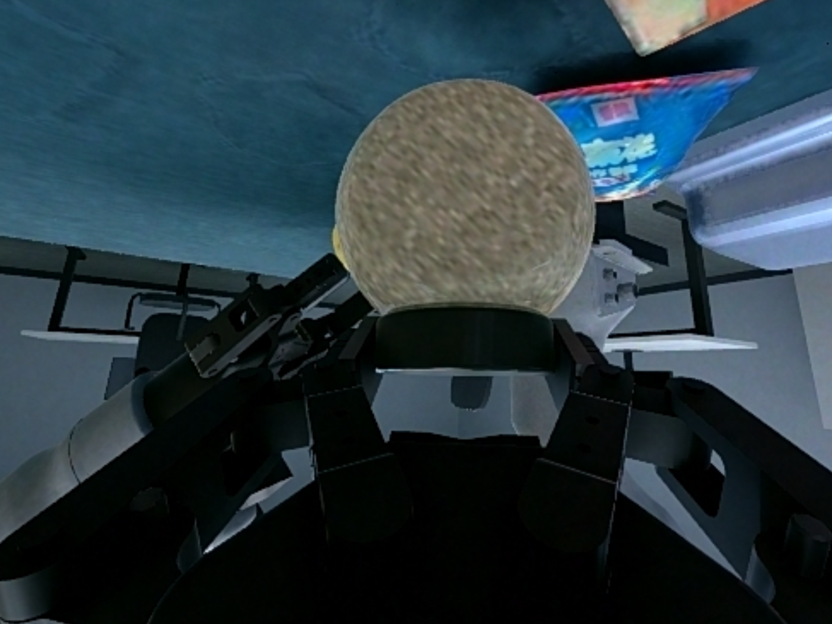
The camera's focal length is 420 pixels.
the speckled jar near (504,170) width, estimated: 81 mm
